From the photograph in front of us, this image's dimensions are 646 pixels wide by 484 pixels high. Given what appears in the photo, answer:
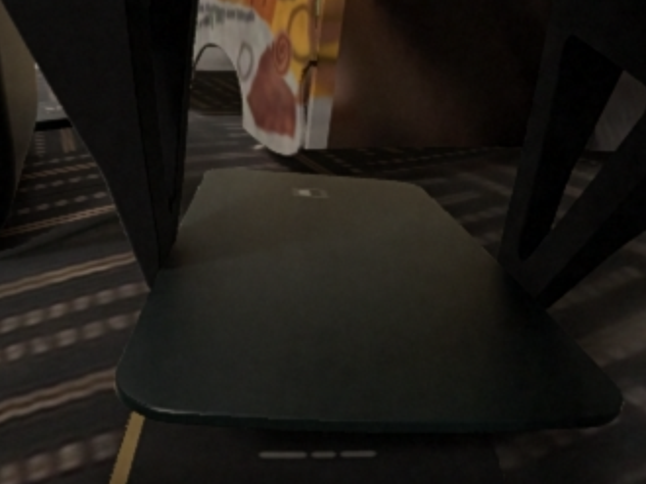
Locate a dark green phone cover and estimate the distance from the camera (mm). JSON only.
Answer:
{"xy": [367, 316], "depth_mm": 102}

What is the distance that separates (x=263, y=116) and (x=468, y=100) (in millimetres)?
91

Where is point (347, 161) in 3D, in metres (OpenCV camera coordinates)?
(0.011, -0.037, 0.286)

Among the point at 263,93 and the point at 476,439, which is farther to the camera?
the point at 263,93

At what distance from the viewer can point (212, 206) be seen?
0.159m

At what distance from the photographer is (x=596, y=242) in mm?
101

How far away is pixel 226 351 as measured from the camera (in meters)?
0.085

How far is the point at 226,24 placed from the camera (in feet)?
0.922

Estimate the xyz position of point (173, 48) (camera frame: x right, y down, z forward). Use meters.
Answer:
(-0.028, -0.037, 0.114)

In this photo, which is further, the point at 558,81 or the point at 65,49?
the point at 558,81

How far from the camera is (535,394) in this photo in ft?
0.265

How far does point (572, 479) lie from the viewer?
0.108 meters

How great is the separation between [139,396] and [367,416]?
2.7cm

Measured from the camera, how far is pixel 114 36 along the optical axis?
7.2 cm

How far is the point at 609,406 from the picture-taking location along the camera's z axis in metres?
0.078

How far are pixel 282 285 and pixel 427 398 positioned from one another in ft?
0.135

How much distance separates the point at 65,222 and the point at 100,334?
72mm

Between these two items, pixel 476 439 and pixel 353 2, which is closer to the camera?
pixel 476 439
